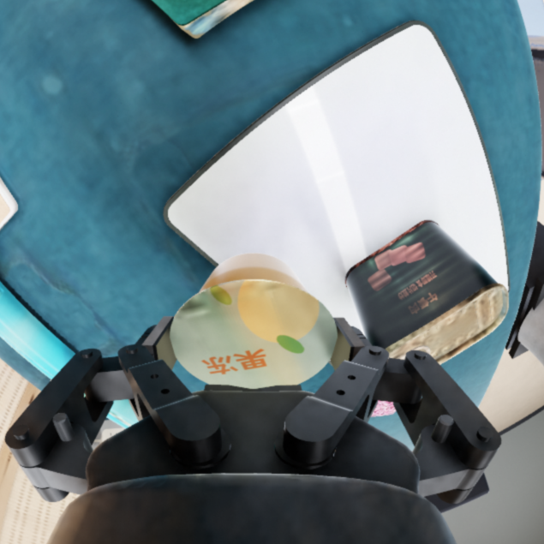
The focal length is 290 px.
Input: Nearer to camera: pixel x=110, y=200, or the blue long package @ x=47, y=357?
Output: Pixel x=110, y=200 is closer.
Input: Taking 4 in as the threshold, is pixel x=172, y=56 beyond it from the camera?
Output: Yep
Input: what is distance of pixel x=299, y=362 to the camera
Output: It's 14.3 cm away.
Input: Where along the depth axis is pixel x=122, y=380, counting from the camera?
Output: Close to 9.5 cm.
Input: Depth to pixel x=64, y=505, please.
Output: Approximately 43.7 cm.
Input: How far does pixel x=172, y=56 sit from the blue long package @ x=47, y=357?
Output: Around 29.4 cm, point to point.
